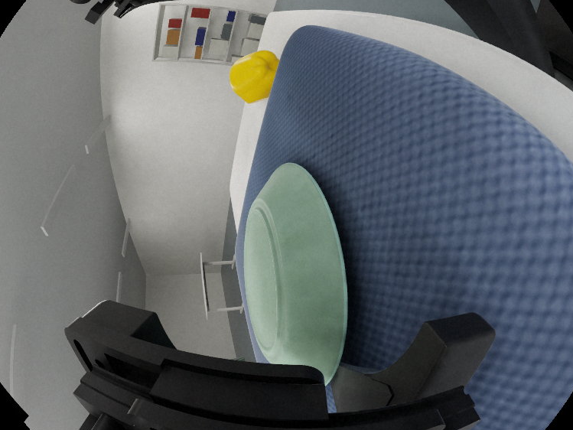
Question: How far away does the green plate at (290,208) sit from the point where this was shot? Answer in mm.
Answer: roughly 143 mm

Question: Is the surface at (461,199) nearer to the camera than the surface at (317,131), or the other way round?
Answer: the surface at (461,199)

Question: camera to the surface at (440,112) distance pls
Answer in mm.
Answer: roughly 68 mm

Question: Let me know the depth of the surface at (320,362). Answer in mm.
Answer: roughly 116 mm

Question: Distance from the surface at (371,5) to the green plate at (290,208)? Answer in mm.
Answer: roughly 1880 mm

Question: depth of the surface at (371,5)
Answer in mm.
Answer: roughly 1104 mm

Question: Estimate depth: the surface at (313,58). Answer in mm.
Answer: roughly 150 mm

